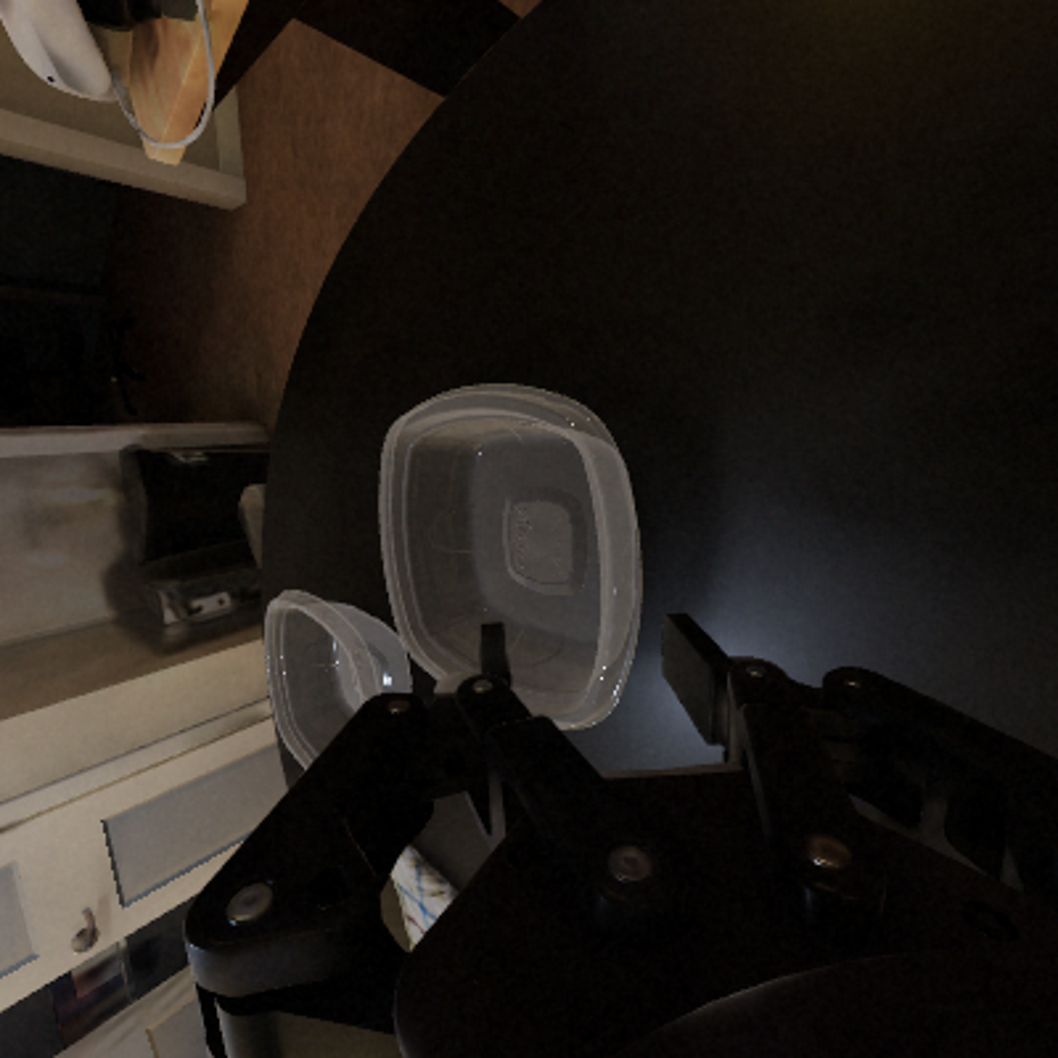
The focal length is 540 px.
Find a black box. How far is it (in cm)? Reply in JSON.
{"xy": [199, 495], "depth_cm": 184.0}
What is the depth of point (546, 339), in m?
0.300
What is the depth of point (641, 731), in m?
0.303
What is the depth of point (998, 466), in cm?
18.3
